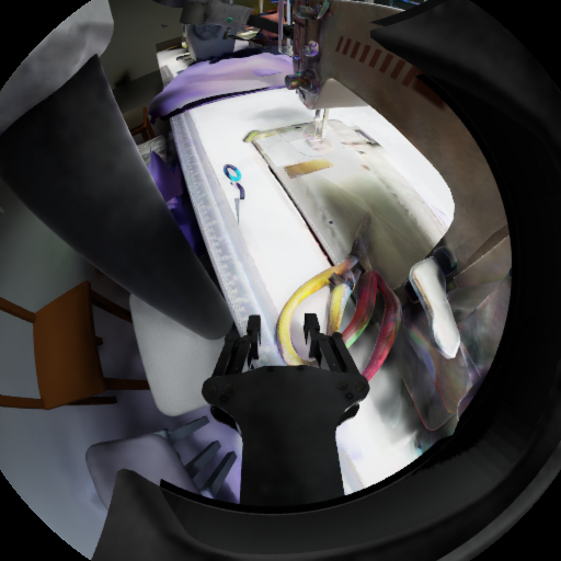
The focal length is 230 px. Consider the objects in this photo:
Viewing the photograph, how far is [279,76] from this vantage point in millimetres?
435

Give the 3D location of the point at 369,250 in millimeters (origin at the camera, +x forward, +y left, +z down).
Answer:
(240, -97, -33)

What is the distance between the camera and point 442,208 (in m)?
0.273

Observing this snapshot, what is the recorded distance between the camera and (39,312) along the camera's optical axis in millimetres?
516

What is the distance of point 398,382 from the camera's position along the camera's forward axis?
0.186 meters

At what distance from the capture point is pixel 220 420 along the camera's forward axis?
0.374ft

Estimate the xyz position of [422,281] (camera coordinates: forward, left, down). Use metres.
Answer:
(0.115, -0.080, 0.000)

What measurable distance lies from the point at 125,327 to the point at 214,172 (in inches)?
38.77

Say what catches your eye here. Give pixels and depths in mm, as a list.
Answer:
- sewing machine plate (302, 132): 330 mm
- sewing machine lever (427, 277): 117 mm

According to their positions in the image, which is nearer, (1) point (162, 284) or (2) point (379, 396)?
(2) point (379, 396)

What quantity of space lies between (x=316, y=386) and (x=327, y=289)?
0.122 m

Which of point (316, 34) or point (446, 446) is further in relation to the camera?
point (316, 34)

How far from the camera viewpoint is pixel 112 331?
0.917 meters

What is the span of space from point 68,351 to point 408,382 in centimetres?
82.6

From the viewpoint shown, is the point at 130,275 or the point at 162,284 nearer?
the point at 130,275

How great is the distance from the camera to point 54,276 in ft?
3.379

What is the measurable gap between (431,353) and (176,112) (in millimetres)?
597

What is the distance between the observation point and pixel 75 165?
0.111 metres
